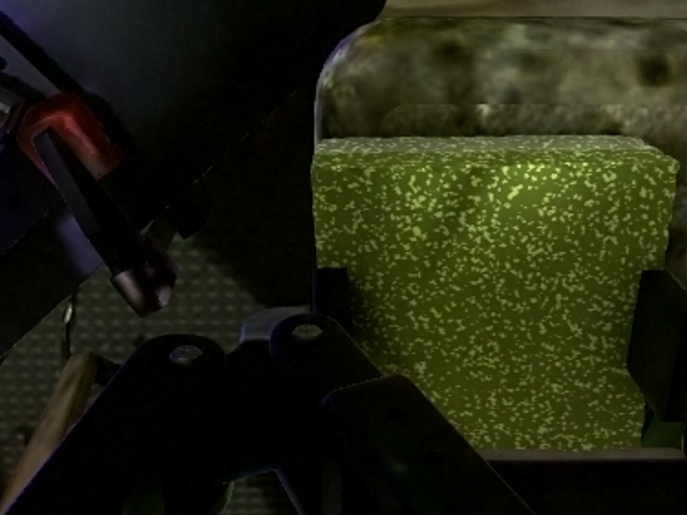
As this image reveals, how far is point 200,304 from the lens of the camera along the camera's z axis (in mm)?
1274

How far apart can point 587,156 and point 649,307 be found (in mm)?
31

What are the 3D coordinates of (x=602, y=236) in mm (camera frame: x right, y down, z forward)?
(50, -4, 144)

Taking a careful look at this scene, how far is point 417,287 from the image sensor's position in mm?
148

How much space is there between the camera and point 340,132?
16.1 centimetres

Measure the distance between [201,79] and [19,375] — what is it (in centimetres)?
110.4

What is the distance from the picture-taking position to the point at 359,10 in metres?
0.366

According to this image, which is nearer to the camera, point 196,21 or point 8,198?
point 196,21

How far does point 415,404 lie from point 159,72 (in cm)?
32.0

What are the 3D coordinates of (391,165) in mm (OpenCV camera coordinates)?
(9, -17, 139)

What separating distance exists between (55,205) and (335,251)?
304mm

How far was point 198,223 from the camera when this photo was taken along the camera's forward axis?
47.3cm

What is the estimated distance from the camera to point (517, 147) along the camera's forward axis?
0.489 feet

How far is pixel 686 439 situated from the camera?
0.432 feet

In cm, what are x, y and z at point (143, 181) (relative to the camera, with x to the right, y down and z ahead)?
(-10.6, -4.1, 40.2)

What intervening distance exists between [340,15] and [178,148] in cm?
11.0

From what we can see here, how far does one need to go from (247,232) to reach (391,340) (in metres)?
1.081

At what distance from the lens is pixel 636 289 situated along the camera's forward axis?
0.149m

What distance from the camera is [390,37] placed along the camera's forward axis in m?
0.157
